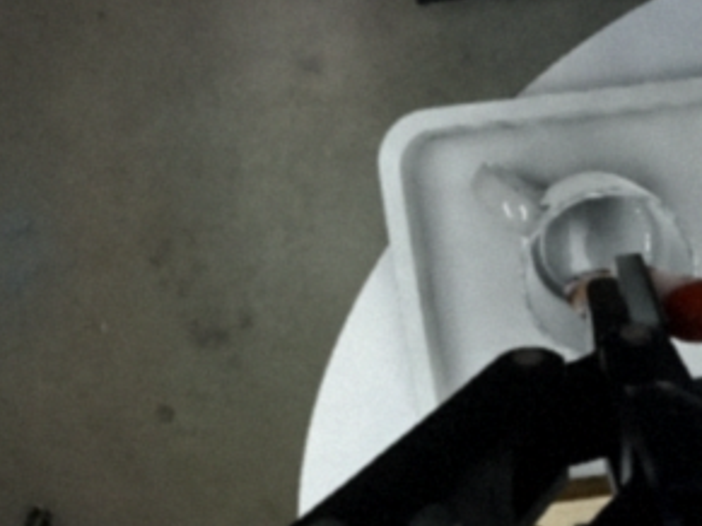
point column 404, row 47 depth estimate ... 112.6 centimetres
point column 536, row 148 depth estimate ... 40.4 centimetres
point column 104, row 66 depth estimate ... 125.6 centimetres
point column 418, row 68 depth estimate ... 112.8 centimetres
